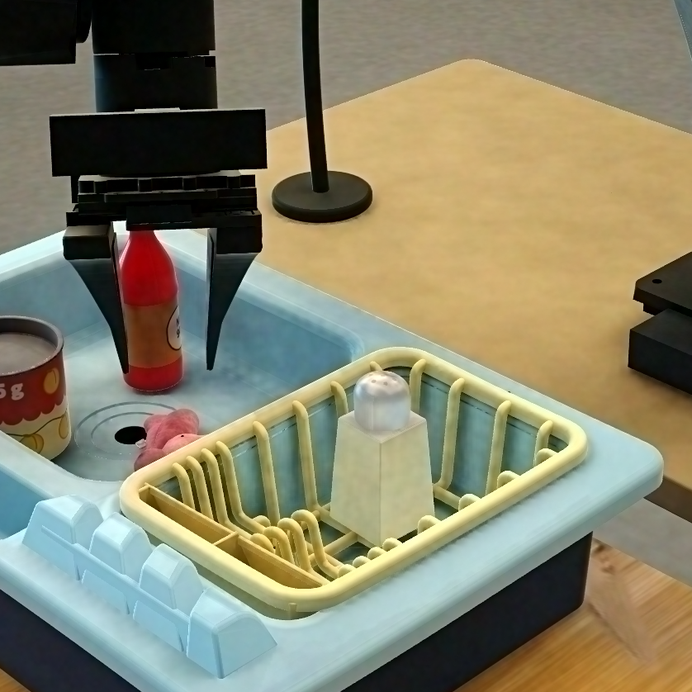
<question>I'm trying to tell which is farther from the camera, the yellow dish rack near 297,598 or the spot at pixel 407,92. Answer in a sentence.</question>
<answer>The spot at pixel 407,92 is the more distant one.</answer>
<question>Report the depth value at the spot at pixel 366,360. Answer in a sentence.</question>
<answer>The spot at pixel 366,360 sits about 947 mm away.</answer>
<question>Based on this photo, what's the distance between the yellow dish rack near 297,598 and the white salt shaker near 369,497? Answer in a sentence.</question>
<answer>They're about 120 mm apart.</answer>
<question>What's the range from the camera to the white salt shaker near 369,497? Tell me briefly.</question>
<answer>About 896 mm from the camera.</answer>
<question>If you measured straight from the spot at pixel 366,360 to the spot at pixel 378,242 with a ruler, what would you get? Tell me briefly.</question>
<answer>394 mm or so.</answer>
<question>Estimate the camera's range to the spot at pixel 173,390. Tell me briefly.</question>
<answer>Depth: 1054 mm.</answer>
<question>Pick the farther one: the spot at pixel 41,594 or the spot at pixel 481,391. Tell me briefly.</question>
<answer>Probably the spot at pixel 481,391.</answer>
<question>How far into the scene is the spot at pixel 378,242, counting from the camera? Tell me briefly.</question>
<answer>Maybe 1333 mm.</answer>
